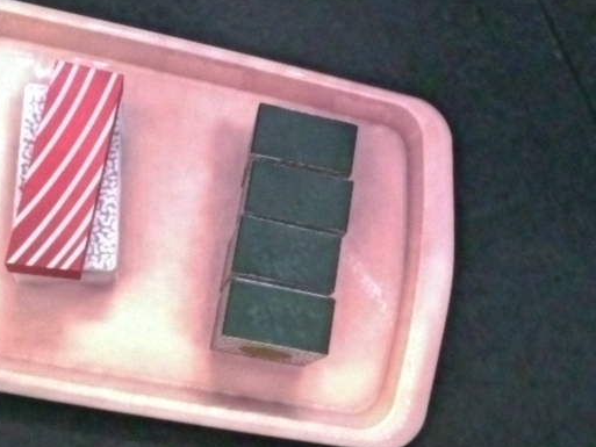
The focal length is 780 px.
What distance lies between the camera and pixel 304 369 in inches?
12.05

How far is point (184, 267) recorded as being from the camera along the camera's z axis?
1.007 feet

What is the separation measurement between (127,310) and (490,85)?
0.195 m

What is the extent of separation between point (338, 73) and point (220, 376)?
0.144 meters

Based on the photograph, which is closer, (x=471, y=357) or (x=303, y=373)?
(x=303, y=373)

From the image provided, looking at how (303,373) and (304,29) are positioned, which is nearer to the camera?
(303,373)

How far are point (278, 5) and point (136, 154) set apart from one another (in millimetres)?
97

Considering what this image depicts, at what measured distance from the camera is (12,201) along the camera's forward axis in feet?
0.982

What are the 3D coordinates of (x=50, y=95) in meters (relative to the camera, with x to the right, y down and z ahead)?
(-0.088, -0.045, 0.278)

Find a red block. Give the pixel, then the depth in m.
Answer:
(58, 164), 0.271 m

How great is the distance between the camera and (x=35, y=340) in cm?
28.7

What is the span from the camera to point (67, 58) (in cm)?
32.1

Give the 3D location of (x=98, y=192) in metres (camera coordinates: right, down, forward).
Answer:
(-0.070, -0.011, 0.274)

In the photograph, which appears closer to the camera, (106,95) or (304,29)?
(106,95)

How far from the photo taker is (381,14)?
0.364m

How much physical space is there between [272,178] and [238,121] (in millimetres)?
54

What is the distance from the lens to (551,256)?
0.348 meters

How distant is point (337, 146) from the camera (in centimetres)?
29.3
